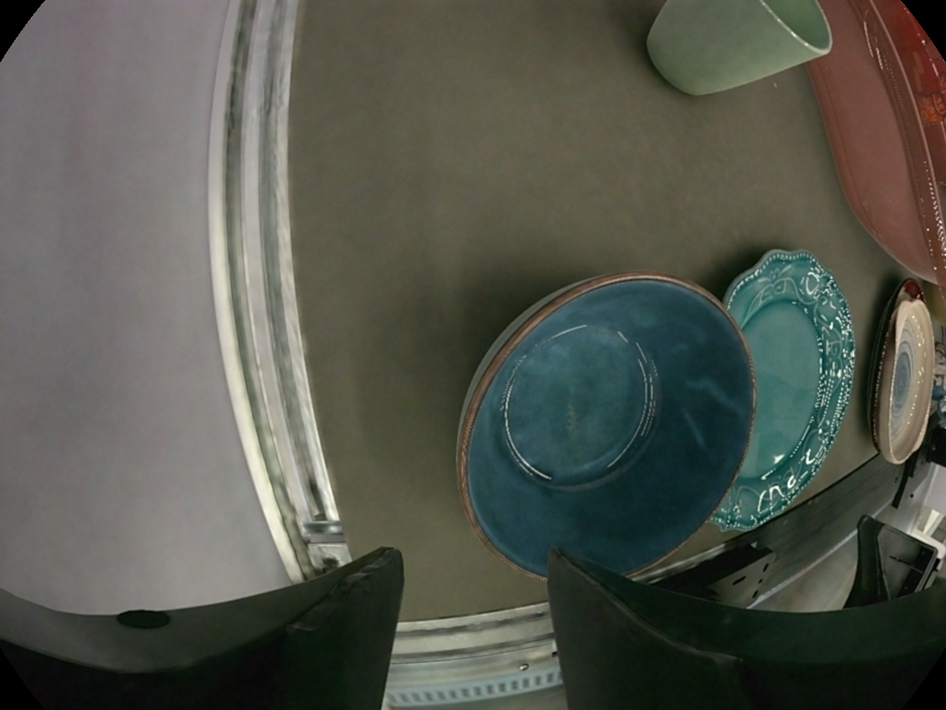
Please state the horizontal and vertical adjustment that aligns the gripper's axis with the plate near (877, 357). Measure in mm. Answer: You'd move 394 mm right and 14 mm down.
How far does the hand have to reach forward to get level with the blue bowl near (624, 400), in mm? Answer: Still 113 mm.
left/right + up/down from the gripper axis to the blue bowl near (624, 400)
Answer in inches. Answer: It's 3.3 in right and 1.0 in down.
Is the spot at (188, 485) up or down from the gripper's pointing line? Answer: It's down.
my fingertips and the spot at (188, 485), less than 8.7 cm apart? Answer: no
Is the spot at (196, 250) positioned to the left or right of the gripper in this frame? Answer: left
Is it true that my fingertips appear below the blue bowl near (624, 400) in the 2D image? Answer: Yes.
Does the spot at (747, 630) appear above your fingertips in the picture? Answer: No.
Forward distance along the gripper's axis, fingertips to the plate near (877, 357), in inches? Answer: About 5.6 in along the axis.
